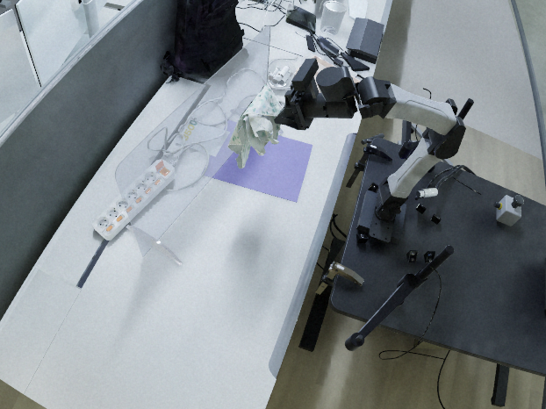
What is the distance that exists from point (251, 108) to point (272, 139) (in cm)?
8.7

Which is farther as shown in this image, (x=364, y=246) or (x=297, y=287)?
(x=364, y=246)

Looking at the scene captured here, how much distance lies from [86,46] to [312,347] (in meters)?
1.453

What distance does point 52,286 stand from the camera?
1091 mm

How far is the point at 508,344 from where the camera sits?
3.870 feet

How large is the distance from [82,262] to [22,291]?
20.4 centimetres

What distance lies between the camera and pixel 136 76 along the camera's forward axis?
4.665ft

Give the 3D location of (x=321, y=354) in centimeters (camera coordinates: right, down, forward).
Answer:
(22.1, 66.6, 182.7)

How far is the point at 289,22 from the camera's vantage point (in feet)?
6.263

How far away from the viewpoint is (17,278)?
1.112 metres

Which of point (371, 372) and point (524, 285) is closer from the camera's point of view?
point (524, 285)

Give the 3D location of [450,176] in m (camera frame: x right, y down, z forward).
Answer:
(0.645, -0.098, 1.462)

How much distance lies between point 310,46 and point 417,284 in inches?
48.11

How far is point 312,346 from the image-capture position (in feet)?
5.845

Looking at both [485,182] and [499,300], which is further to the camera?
[485,182]

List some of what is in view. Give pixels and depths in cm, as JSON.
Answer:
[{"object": "green patterned cloth", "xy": [255, 118], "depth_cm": 95.9}, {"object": "black backpack", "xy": [197, 1], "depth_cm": 133.1}, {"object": "clear plastic container", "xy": [328, 16], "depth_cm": 182.3}, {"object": "transparent screen", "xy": [209, 122], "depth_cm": 116.7}, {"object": "dark gray box", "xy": [366, 28], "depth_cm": 190.5}]

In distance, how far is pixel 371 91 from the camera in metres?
0.862

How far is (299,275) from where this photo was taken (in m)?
1.234
